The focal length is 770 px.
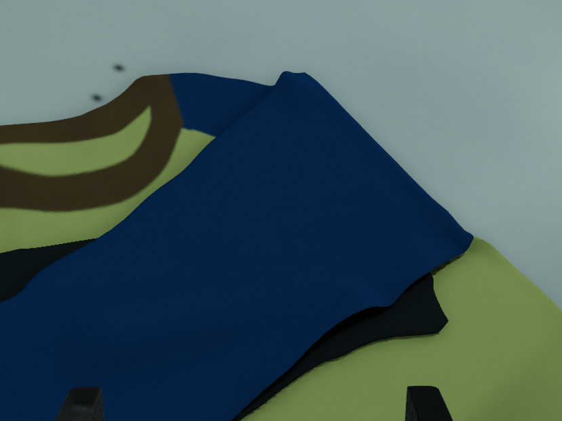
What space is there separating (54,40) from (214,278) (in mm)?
187

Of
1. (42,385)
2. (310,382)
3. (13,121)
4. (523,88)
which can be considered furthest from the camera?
(523,88)

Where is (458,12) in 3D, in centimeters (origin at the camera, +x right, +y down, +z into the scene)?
(14.5, -16.3, 63.5)

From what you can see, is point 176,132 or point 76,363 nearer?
point 76,363

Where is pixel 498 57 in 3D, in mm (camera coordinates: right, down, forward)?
(172, -121, 611)

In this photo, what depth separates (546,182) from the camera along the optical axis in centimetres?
53.1

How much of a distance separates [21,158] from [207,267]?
109 mm

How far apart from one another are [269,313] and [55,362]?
0.10 m

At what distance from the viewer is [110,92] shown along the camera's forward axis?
444 millimetres

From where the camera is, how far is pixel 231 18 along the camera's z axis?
527 mm

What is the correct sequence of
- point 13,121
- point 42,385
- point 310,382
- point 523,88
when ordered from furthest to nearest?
point 523,88
point 13,121
point 310,382
point 42,385

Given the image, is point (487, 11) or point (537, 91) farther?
point (487, 11)

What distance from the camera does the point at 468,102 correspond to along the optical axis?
22.01 inches

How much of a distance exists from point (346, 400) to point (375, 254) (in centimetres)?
8.8

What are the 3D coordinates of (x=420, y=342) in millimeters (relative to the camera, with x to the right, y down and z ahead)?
(72, 69, 403)

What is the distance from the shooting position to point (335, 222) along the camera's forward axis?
0.43m

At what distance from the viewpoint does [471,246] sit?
1.497 feet

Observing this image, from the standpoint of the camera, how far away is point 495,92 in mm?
578

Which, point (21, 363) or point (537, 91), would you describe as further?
point (537, 91)

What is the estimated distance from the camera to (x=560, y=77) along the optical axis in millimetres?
624

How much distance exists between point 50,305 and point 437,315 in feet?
0.66

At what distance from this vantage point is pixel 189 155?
42.7cm
